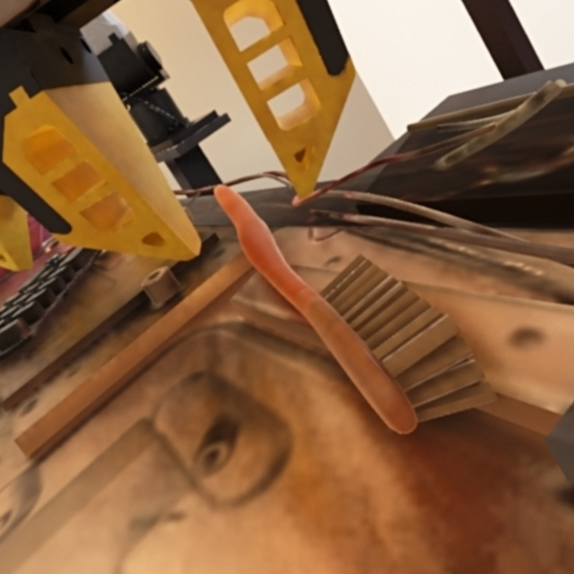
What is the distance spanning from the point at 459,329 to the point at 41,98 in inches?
3.52

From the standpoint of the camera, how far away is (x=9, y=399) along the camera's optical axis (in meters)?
0.16

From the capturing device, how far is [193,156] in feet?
2.09

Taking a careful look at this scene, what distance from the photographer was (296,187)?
130 millimetres

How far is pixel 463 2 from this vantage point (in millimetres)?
672

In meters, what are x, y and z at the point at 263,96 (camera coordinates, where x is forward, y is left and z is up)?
(0.110, 0.006, 0.045)

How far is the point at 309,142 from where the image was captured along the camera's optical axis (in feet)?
0.40

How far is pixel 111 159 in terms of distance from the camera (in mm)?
112

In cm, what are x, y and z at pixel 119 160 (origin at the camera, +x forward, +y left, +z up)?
(11.8, 4.3, 3.3)

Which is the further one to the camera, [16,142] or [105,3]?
[105,3]

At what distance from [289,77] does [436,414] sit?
72mm

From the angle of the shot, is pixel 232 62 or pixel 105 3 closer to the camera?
pixel 232 62

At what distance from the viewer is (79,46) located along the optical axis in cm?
13.3

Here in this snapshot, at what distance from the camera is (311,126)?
0.388ft

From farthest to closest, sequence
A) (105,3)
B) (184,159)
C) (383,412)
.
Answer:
(184,159)
(105,3)
(383,412)

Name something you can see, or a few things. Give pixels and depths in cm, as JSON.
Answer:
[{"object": "orange brush", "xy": [407, 367], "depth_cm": 7.6}]

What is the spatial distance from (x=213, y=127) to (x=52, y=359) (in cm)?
44.4

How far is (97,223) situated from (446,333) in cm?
8.8
